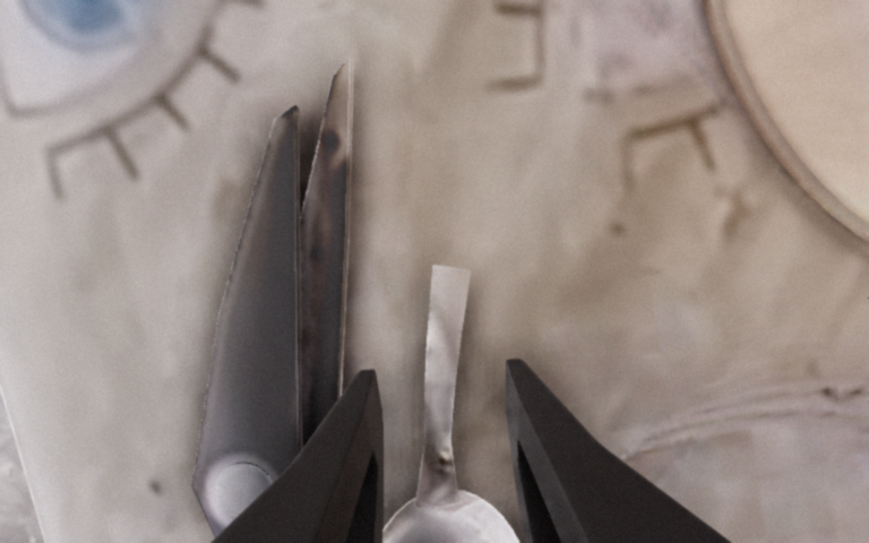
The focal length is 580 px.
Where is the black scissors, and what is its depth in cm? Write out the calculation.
Position in the image: (284, 385)
Endpoints: (226, 287), (346, 306)
Size in pixels = √((346 - 226)² + (306 - 287)²) = 121 px
Actual size ≈ 2.4 cm
Distance = focal length · actual size / size in pixels = 580 · 2.4 / 121 = 11.5 cm
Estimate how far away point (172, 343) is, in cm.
12.3
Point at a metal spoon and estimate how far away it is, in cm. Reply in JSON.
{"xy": [456, 507], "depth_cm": 12.0}
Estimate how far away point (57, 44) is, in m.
0.114
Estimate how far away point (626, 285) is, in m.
0.120
